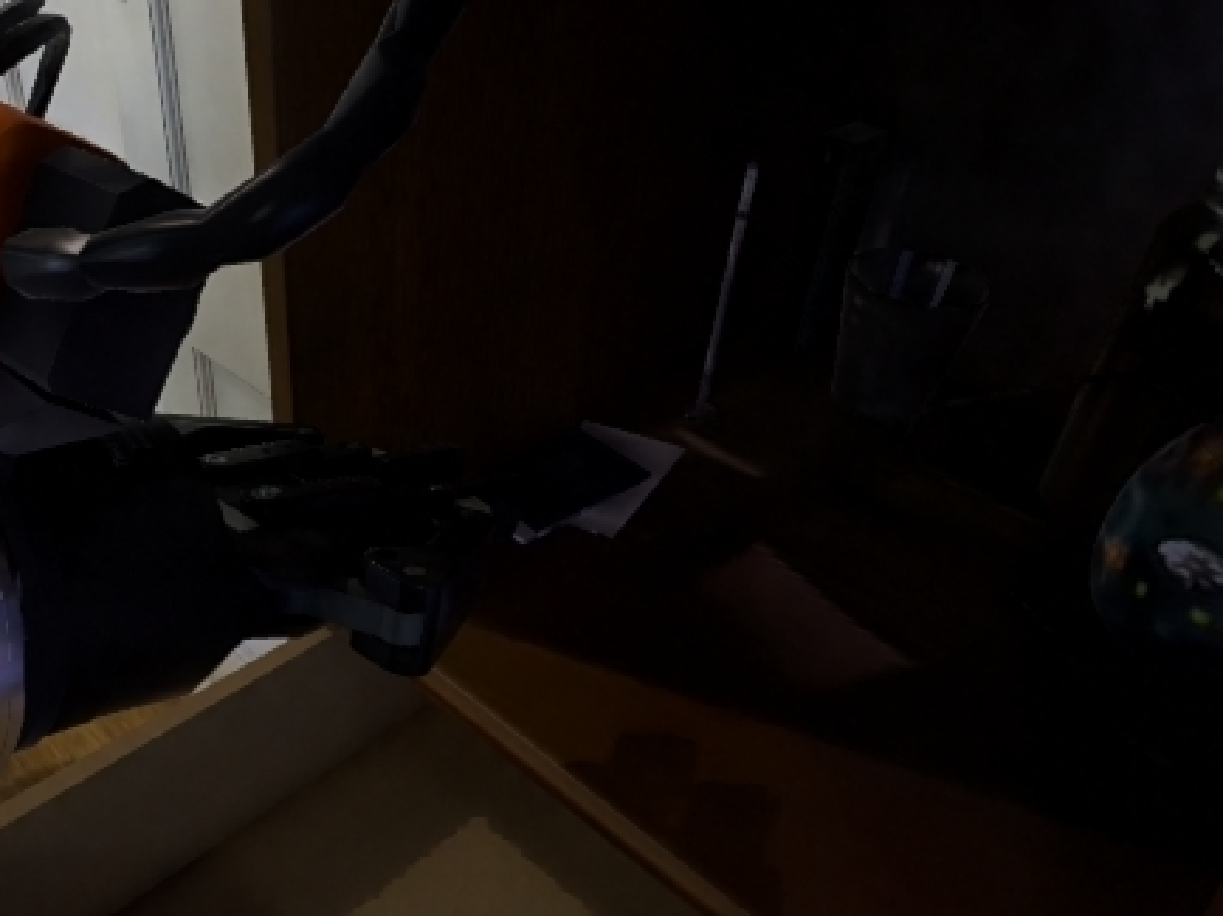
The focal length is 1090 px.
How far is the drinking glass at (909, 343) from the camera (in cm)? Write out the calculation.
Actual size ≈ 9.4 cm
Endpoints: (898, 422), (923, 251)
Size in the image = sqrt((923 - 898)^2 + (422 - 251)^2) = 173 px
Depth = focal length * actual size / size in the image = 1090 * 9.4 / 173 = 59.2 cm
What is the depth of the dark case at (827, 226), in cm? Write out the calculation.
Actual size ≈ 13.1 cm
Endpoints: (790, 357), (858, 121)
Size in the image = sqrt((858 - 790)^2 + (357 - 121)^2) = 246 px
Depth = focal length * actual size / size in the image = 1090 * 13.1 / 246 = 58.0 cm
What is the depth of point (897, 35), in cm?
57.8
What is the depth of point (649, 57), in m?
0.471
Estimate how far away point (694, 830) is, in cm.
38.0
